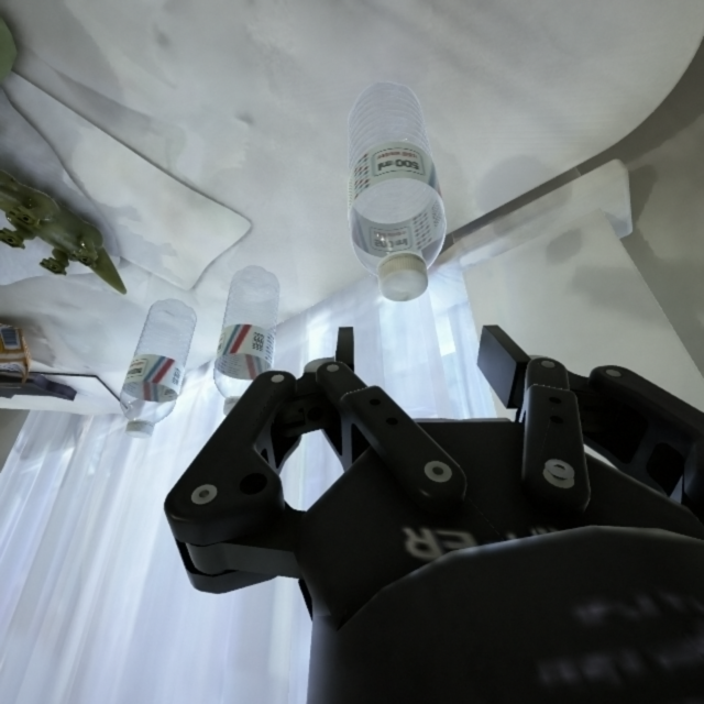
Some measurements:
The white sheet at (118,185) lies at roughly 34.8 centimetres from the camera.
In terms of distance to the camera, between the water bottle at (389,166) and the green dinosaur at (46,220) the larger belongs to the green dinosaur.
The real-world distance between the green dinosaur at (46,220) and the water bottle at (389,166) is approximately 34.6 centimetres.
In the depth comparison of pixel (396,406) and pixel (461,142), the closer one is pixel (396,406).
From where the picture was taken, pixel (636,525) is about 6.8 centimetres away.
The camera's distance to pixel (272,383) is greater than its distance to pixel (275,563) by 4.0 centimetres.
